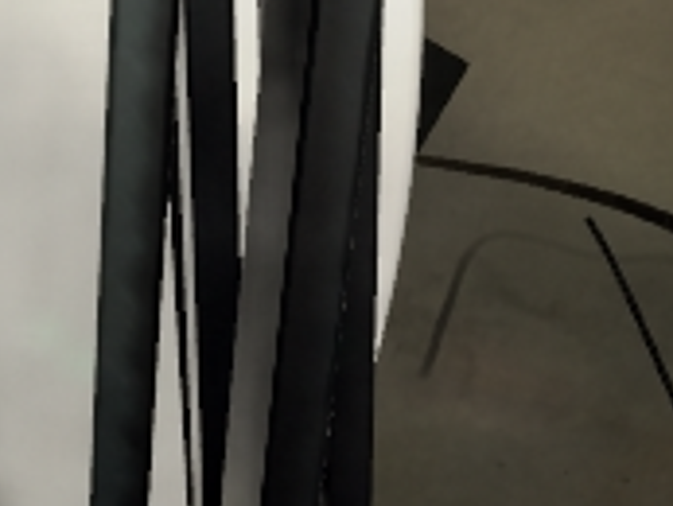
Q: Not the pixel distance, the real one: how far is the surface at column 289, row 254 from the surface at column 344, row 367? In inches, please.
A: 1.4 in
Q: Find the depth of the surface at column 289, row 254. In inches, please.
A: 3.1 in
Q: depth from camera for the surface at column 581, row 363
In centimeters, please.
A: 118.4 cm
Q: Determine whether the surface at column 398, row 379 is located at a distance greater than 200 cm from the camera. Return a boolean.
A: false
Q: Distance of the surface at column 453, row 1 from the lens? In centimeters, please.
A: 103.4 cm
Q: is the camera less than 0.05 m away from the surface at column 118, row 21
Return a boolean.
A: false
